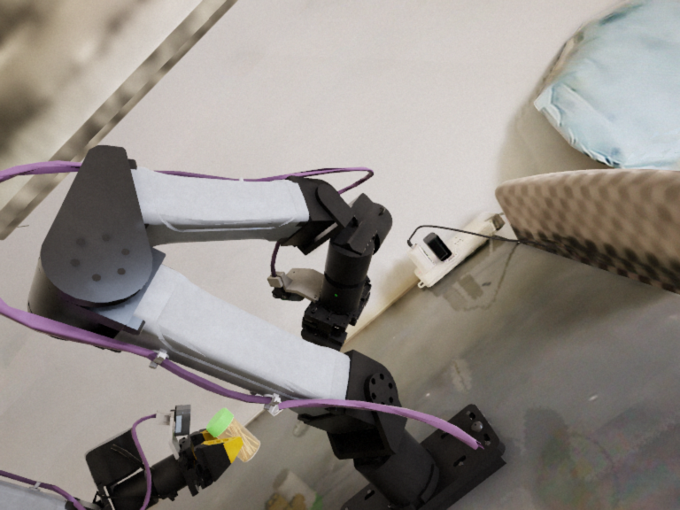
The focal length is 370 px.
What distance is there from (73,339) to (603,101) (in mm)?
937

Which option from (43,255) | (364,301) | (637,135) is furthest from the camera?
(637,135)

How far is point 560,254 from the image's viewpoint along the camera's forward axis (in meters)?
0.697

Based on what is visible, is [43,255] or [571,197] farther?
[571,197]

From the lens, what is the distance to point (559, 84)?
757mm

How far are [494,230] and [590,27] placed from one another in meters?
0.451

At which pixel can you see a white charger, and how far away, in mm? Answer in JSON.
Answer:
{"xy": [421, 262], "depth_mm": 778}

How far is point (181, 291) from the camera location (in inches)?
11.34

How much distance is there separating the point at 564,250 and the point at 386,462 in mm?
529

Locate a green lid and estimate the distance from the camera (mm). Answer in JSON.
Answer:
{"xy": [223, 416], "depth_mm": 650}

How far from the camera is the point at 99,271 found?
24.1cm

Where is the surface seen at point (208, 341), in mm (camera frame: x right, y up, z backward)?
(-102, -67, -291)

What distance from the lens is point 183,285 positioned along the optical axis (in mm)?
291

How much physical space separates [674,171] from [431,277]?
434 mm

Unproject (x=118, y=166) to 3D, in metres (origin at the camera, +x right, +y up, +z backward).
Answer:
(-0.166, 0.066, -0.279)

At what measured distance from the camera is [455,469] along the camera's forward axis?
0.362 metres

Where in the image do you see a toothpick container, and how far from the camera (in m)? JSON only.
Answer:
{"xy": [246, 449], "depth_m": 0.656}

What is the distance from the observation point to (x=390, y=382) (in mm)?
373

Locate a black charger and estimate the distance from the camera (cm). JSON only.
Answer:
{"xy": [432, 239], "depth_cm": 75.9}

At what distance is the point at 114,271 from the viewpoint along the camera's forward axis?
0.247 meters

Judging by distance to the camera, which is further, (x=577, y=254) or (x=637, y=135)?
(x=637, y=135)
